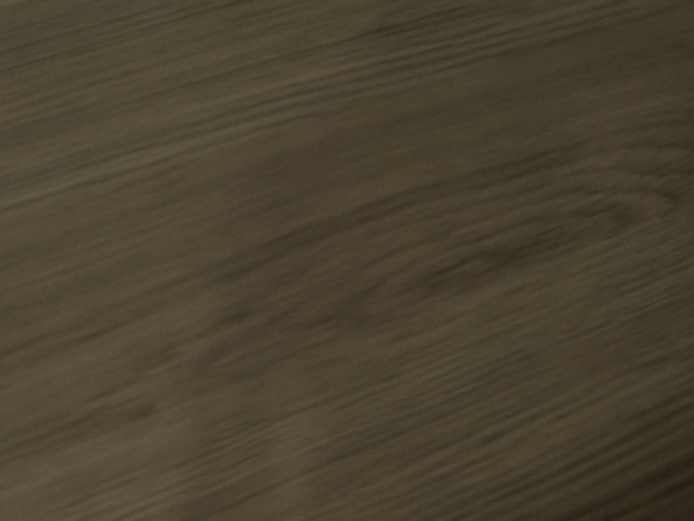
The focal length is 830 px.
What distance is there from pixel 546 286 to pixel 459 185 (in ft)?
0.13

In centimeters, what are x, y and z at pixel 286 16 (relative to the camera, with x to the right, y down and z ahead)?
(-2.0, -8.1, 27.6)

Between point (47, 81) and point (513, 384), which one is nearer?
point (513, 384)

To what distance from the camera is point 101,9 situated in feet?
0.91

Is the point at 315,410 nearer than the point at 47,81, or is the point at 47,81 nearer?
the point at 315,410

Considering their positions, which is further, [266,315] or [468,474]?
[266,315]

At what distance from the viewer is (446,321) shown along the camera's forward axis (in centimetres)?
22.3

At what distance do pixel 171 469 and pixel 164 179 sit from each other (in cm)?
8.6

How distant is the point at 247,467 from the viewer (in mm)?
205

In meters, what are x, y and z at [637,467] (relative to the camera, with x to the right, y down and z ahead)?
(0.072, 0.051, 0.204)

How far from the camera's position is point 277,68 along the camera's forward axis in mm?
265

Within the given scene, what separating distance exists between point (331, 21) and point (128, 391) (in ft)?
0.45

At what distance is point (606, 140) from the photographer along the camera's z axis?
0.825 feet

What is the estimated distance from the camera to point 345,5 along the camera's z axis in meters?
0.28

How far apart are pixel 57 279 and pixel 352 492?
99 millimetres

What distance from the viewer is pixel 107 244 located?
0.23 m

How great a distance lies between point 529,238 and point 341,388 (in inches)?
2.74

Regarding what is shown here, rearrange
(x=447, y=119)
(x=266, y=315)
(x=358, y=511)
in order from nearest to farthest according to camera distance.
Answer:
(x=358, y=511) → (x=266, y=315) → (x=447, y=119)

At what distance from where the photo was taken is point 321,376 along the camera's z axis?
216mm

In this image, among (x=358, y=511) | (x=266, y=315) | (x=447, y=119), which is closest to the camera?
(x=358, y=511)

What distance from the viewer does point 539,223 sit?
237mm

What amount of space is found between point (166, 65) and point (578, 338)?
15.2 cm

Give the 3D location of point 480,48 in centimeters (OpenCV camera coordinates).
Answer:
(4.3, -6.9, 26.9)
